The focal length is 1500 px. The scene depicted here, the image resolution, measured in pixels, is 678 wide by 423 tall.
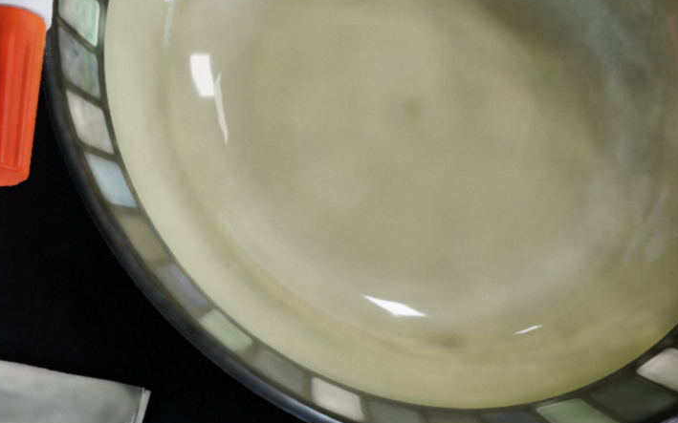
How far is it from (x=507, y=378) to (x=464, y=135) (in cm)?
7.1

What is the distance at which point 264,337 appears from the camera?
344mm

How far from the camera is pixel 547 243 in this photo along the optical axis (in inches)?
15.48

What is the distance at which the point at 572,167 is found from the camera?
40.2 centimetres

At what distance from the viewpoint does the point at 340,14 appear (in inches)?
15.79

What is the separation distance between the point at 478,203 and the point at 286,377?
0.300 ft

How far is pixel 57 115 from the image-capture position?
319 millimetres

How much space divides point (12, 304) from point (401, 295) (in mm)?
97

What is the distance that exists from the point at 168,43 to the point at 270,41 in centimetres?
3.0

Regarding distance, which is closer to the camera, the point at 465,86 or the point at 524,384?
the point at 524,384

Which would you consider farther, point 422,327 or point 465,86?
point 465,86

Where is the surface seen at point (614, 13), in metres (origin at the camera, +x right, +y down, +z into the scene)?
(0.075, -0.054, 0.412)

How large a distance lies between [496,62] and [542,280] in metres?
0.063

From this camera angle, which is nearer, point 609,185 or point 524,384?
point 524,384

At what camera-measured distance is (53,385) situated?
0.357 m

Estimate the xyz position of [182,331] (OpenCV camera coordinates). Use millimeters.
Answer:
(-33, 25, 313)

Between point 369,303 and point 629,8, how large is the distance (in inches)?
4.44

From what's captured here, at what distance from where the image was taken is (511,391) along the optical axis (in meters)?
0.357

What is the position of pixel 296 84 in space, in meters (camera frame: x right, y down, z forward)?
(-0.011, -0.033, 0.392)

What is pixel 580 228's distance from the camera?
39.5cm

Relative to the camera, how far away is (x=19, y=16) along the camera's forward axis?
9.69 inches
